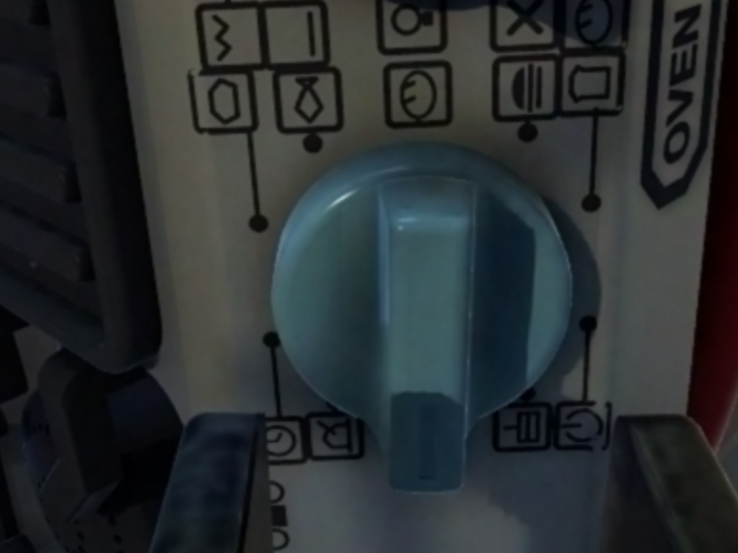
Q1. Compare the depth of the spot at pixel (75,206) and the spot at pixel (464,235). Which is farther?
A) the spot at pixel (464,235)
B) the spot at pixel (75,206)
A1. B

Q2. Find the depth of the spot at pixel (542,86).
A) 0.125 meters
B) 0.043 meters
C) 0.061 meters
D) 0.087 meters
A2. A

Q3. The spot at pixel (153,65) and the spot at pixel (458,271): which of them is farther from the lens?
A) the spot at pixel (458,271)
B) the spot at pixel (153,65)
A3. B

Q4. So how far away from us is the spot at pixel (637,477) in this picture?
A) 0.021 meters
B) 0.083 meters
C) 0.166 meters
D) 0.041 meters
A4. B

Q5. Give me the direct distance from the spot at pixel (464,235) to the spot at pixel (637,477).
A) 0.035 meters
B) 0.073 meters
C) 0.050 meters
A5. A

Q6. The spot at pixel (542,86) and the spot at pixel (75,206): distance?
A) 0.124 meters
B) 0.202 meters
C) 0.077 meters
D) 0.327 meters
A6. C

